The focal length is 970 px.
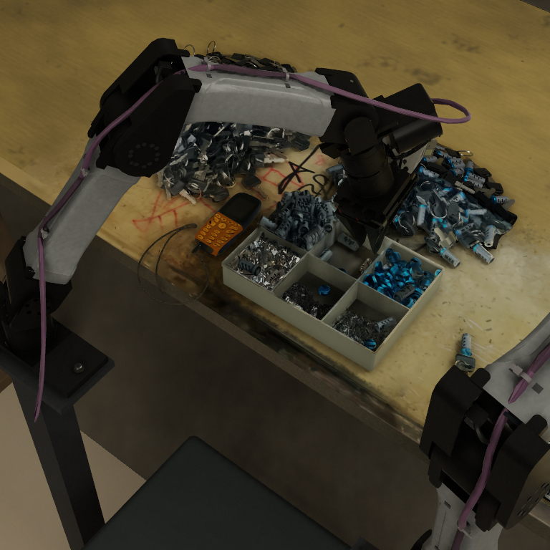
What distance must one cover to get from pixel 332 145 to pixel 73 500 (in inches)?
30.42

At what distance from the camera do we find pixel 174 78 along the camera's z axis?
1.002 metres

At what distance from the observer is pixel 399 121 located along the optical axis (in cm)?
116.2

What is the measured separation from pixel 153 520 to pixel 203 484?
9.3 centimetres

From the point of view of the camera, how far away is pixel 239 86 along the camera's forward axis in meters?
1.043

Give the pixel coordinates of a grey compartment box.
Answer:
(341,292)

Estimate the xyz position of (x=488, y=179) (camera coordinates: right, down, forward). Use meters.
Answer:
(0.330, -0.147, 1.491)

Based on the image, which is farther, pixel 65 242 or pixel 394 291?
pixel 394 291

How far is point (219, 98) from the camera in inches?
40.86

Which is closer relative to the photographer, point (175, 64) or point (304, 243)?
point (175, 64)

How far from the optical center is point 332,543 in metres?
1.418

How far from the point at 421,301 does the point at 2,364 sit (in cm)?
56.2

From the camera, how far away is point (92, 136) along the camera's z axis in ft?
3.565

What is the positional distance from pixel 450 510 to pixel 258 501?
686 millimetres

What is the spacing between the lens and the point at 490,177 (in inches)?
58.93

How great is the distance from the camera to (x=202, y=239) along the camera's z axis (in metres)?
1.388

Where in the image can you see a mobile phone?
(225, 230)

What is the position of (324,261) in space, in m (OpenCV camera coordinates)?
(0.071, -0.020, 1.373)

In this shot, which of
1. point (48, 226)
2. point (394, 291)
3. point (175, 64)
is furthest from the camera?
point (394, 291)
